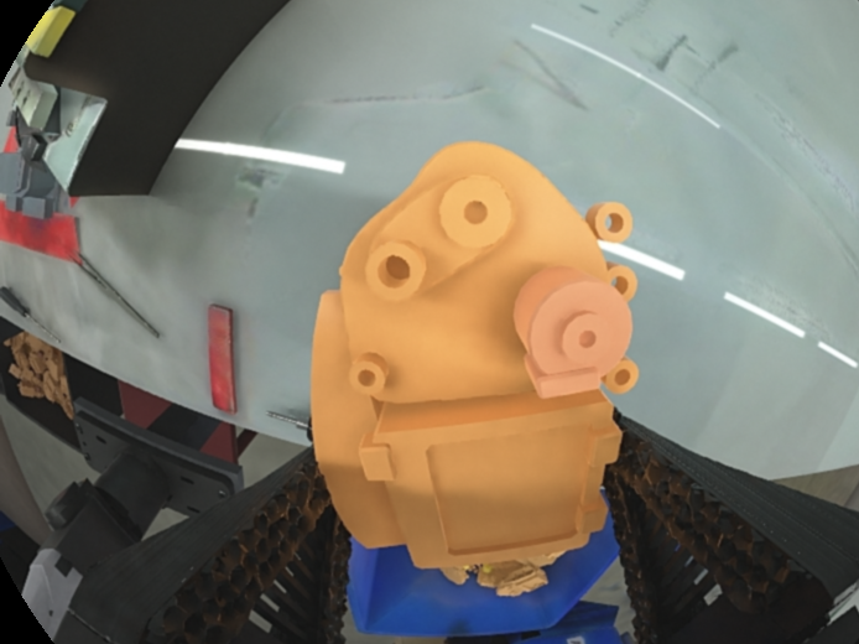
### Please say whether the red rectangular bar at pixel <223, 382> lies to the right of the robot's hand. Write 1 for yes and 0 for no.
0

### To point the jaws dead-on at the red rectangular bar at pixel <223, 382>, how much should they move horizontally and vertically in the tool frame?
176 millimeters to the left and 61 millimeters down

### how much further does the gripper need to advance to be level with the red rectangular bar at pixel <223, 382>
Approx. 109 millimeters

